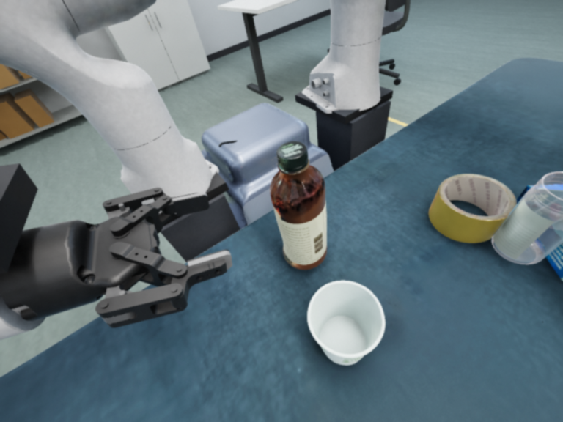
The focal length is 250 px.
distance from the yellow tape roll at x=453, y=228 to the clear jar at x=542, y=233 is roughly 88 mm
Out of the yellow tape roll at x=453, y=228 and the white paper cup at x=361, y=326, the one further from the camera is the yellow tape roll.
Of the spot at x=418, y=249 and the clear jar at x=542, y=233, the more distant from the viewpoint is the spot at x=418, y=249.
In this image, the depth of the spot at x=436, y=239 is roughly 369 mm.
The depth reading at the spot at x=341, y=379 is 275 mm.
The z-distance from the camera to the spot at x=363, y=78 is 575 mm.
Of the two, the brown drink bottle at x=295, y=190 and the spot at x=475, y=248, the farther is the spot at x=475, y=248.
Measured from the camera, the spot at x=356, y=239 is 390 mm away.
